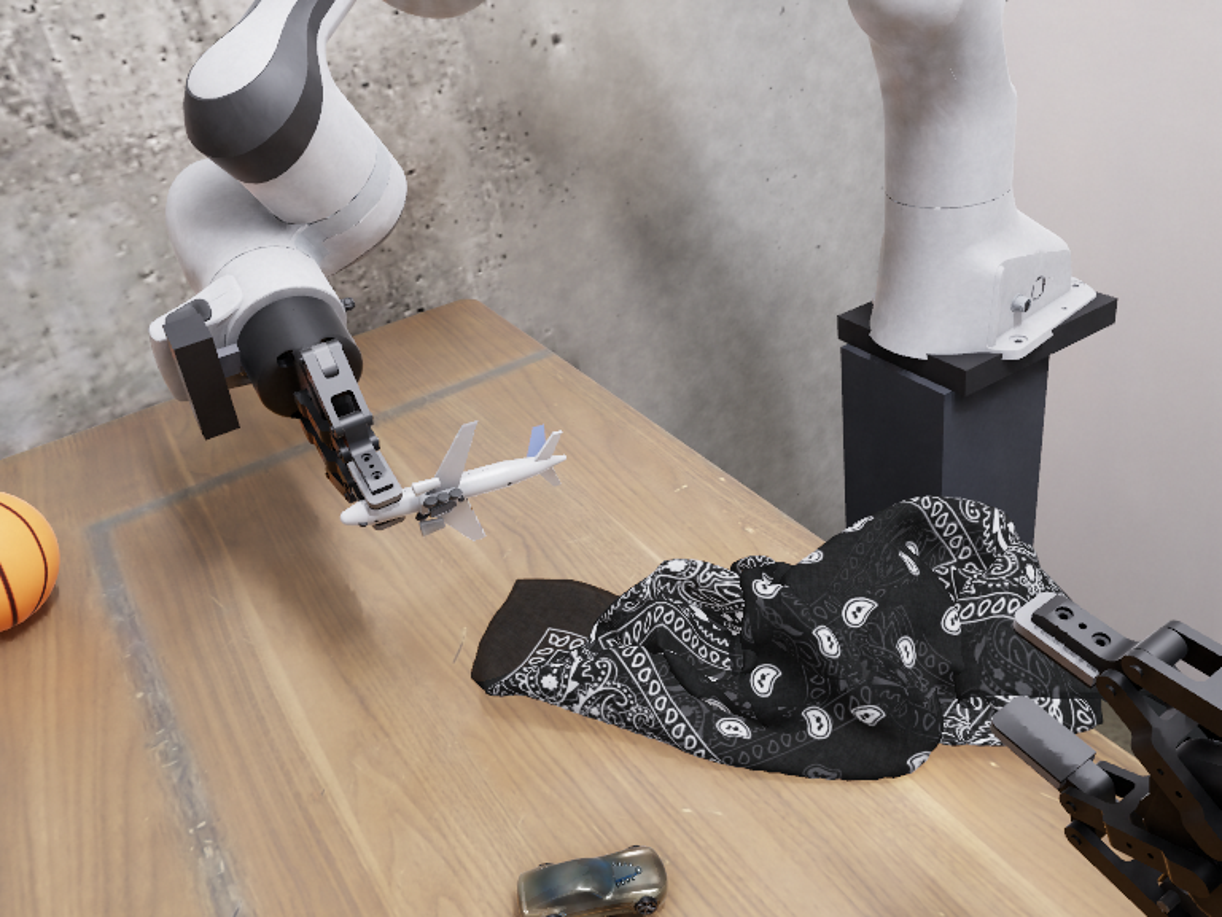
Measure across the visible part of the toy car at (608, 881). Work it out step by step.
Actual size ≈ 8.1 cm
Edges: (517, 885), (668, 879)
Size in the image = √((668 - 517)² + (885 - 879)²) = 151 px
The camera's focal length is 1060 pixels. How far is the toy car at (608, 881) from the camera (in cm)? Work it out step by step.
Distance = focal length · actual size / size in the image = 1060 · 8.1 / 151 = 56.9 cm
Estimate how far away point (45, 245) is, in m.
1.069
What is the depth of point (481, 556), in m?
0.855
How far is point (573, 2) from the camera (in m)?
1.245
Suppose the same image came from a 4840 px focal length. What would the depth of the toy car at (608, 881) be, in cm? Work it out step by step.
Distance = focal length · actual size / size in the image = 4840 · 8.1 / 151 = 259.6 cm
